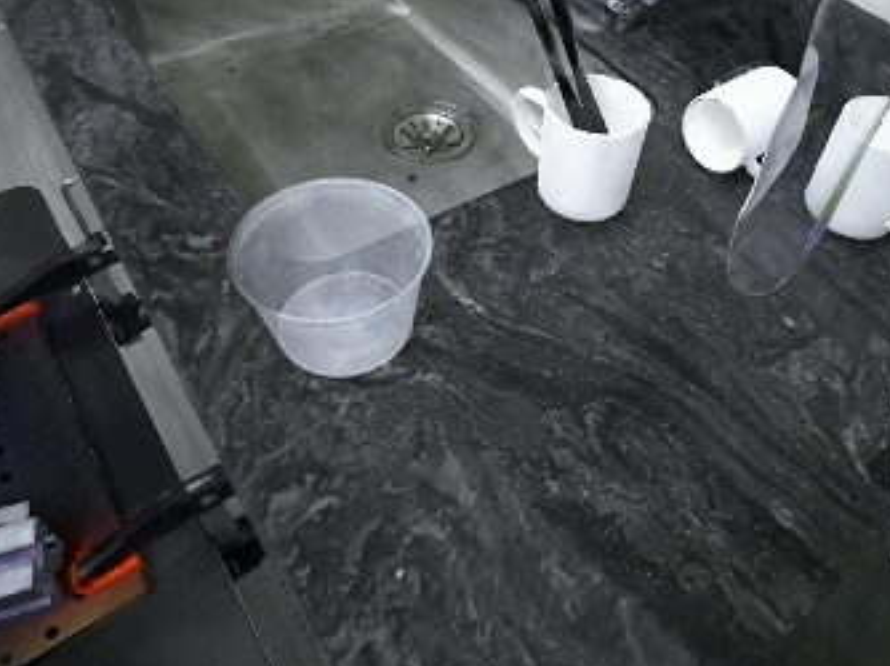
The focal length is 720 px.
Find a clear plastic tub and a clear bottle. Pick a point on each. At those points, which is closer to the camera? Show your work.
Clear plastic tub: pixel (307, 254), depth ~ 48.8 cm
Clear bottle: pixel (859, 70), depth ~ 39.9 cm
Depths: 39.9 < 48.8
Answer: clear bottle
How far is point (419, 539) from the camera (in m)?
0.389
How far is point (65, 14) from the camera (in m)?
0.700
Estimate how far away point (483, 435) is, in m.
0.435
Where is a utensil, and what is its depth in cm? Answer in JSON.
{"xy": [542, 22], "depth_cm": 51.4}
